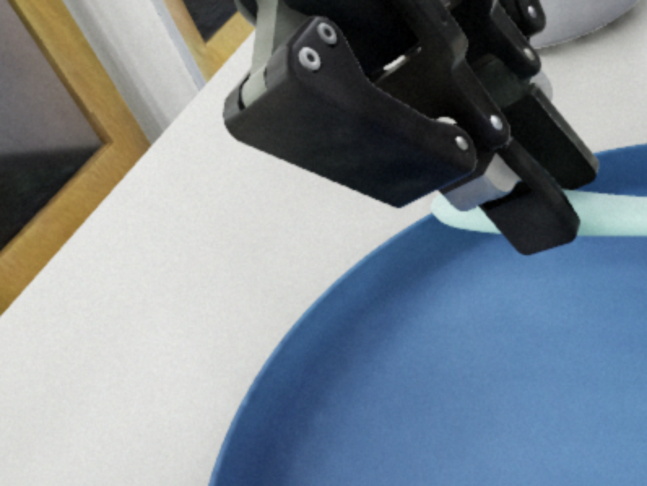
Prompt: Is the surface at 212,106 at less than 90 centimetres from the camera?
A) Yes B) No
Response: A

Prompt: Give me the range from the camera to the surface at 587,291.
A) 11 centimetres B) 16 centimetres C) 24 centimetres
Response: C

Prompt: Tell me how far into the scene the surface at 634,28 sits, measured from the camera.
A) 36 centimetres B) 65 centimetres
Response: A

Prompt: What's the depth of the surface at 324,312 in this frame?
A) 44 centimetres B) 25 centimetres
Response: B

Prompt: How far back from the lens is the surface at 77,324?
A) 7 centimetres B) 16 centimetres C) 34 centimetres
Response: C

Prompt: Could you estimate how far the surface at 470,260 is from the camera?
A) 55 centimetres B) 234 centimetres C) 114 centimetres D) 27 centimetres
Response: D

Prompt: For this image, determine the depth of the surface at 39,277.
A) 67 centimetres B) 116 centimetres C) 199 centimetres D) 39 centimetres
Response: D

